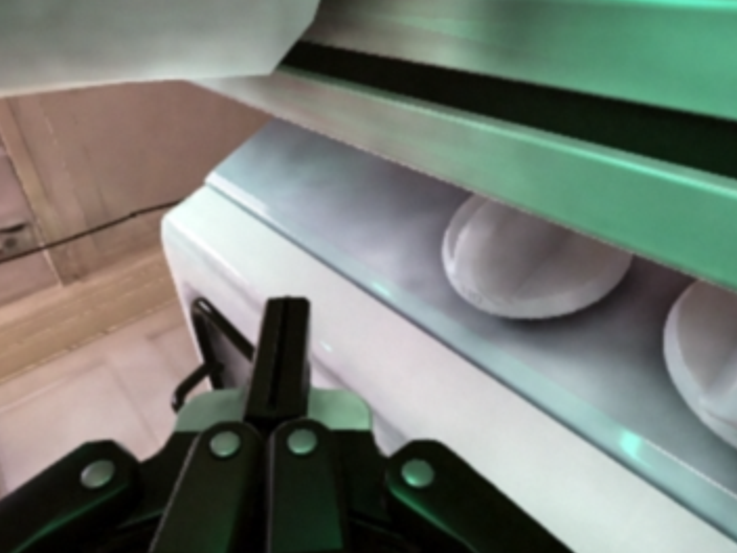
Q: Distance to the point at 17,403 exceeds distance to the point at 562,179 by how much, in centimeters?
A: Looks like 113.3 centimetres.
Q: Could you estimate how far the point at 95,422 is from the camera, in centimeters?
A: It's roughly 116.7 centimetres from the lens.
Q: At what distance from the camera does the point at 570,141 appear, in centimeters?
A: It's about 8.5 centimetres away.
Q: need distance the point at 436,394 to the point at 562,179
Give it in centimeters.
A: Straight line: 8.4 centimetres.
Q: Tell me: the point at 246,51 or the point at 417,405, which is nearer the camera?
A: The point at 246,51, by the look of it.
